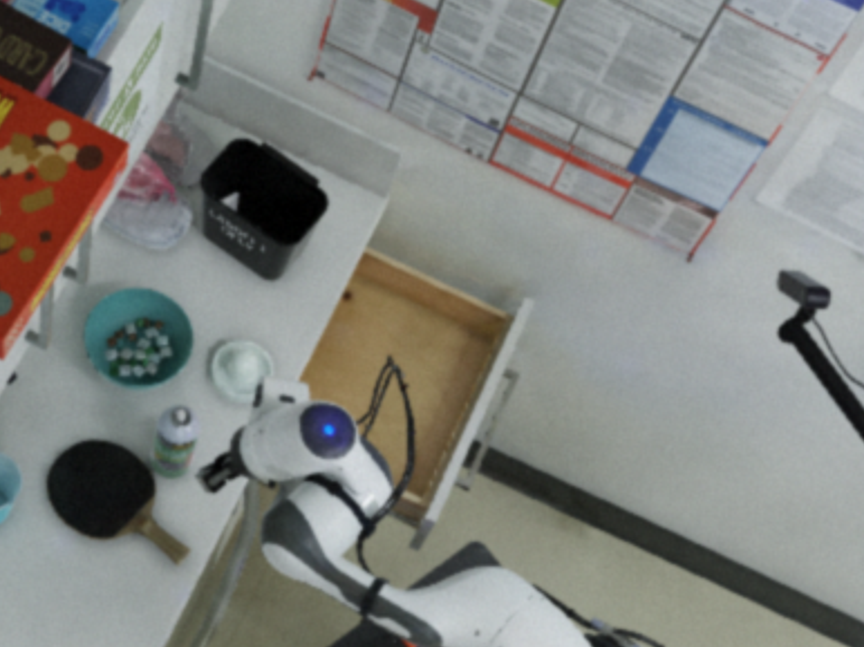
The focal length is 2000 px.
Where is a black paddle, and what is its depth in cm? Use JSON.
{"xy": [86, 493], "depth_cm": 305.8}
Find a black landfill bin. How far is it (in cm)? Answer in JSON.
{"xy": [254, 191], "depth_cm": 329.2}
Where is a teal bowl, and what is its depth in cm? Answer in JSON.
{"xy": [113, 312], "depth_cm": 317.3}
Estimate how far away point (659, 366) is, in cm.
352.5
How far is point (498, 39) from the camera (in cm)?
289.5
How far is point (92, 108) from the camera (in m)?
2.222
